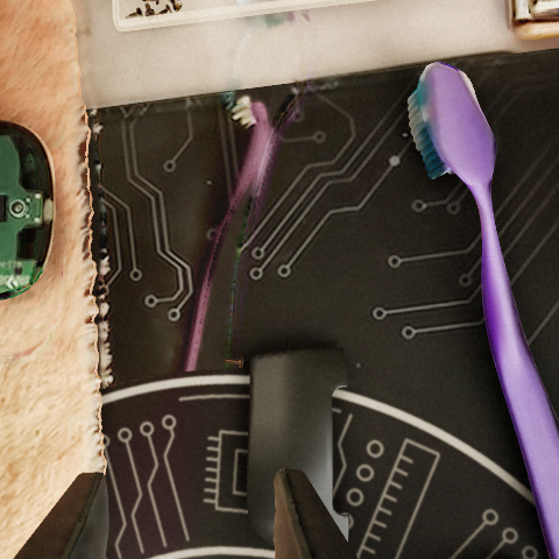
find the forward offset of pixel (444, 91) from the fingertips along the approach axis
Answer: It's 2.9 in.
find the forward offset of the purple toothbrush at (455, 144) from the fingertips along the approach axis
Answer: It's 2.6 in.
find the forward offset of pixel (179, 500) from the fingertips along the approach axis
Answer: It's 1.2 in.
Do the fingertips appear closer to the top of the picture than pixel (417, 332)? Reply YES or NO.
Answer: NO.
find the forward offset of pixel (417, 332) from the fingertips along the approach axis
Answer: It's 2.1 in.
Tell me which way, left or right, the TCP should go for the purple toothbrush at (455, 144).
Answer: Should be right.
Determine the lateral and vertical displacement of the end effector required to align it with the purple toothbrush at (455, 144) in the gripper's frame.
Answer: You'd move 2.7 in right and 2.0 in up.
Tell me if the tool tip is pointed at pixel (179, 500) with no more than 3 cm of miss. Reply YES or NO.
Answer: NO
